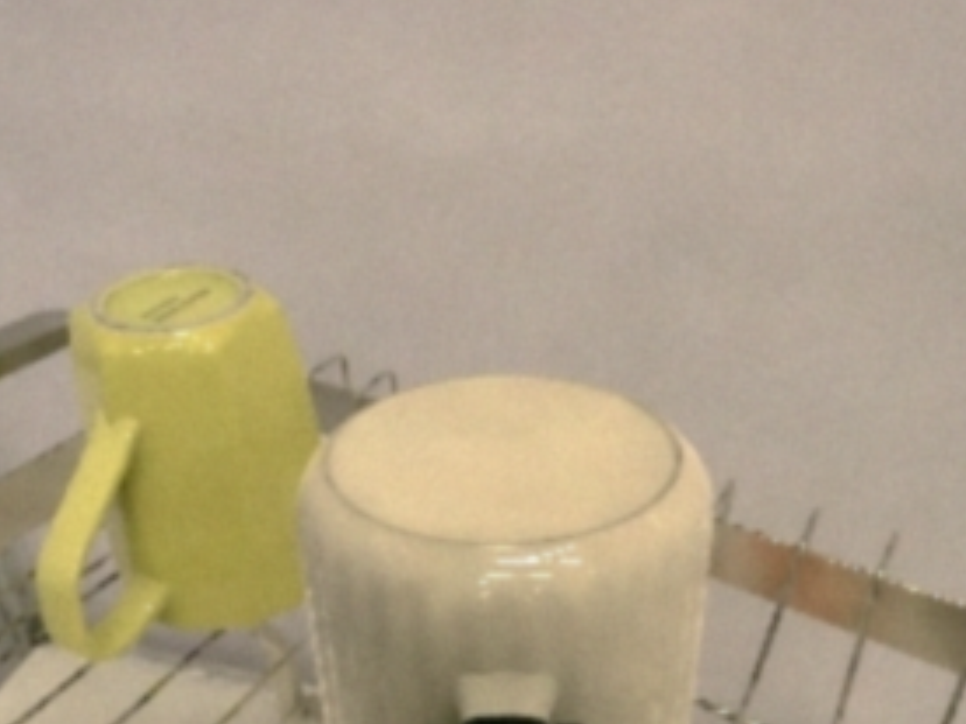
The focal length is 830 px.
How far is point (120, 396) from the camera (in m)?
0.25
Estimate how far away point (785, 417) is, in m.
0.48
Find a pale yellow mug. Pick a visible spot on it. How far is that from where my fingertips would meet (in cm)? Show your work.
Where the fingertips would meet: at (504, 720), depth: about 14.0 cm
Pale yellow mug: at (218, 494), depth: about 26.9 cm
Forward = object depth - fingertip depth = 26.9 - 14.0 = 12.9 cm
Right of the fingertips: about -8.7 cm
Down from the fingertips: about -3.5 cm
Total distance = sqrt(forward^2 + right^2 + down^2) = sqrt(12.9^2 + (-8.7)^2 + (-3.5)^2) = 15.9 cm
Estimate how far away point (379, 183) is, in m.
0.47
